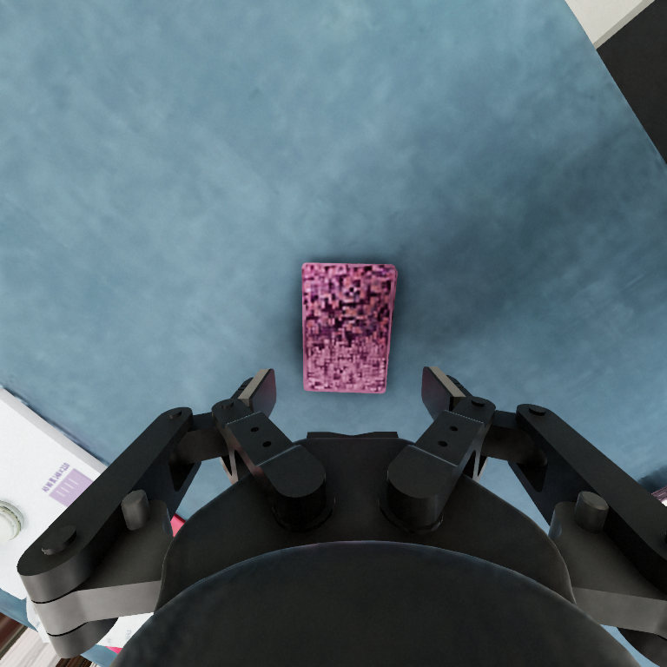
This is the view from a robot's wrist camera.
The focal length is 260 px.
<question>Would you say pixel <488, 544> is behind pixel <325, 383>, depth-wise, from the camera's view? Reply YES or NO.</question>
<answer>NO</answer>
<question>Would you say pixel <191, 446> is behind pixel <281, 445>, depth-wise, from the camera's view? Reply YES or NO.</question>
<answer>YES</answer>
<question>Depth to pixel <107, 480>, please.</question>
<answer>Pixel <107, 480> is at a depth of 6.9 centimetres.</answer>
<question>Any idea how far pixel <114, 542> is from pixel <328, 465>?</question>
<answer>Going straight from pixel <114, 542> to pixel <328, 465> covers 5.3 centimetres.</answer>
<question>Tell me the distance from the viewpoint to pixel <114, 542>.</question>
<answer>Relative to the camera, pixel <114, 542> sits at a depth of 6.0 centimetres.</answer>
<question>Let me know the depth of pixel <328, 465>.</question>
<answer>Pixel <328, 465> has a depth from the camera of 7.3 centimetres.</answer>
<question>What is the Euclidean distance between pixel <191, 446> and pixel <325, 383>?</question>
<answer>The straight-line distance between pixel <191, 446> and pixel <325, 383> is 9.9 centimetres.</answer>
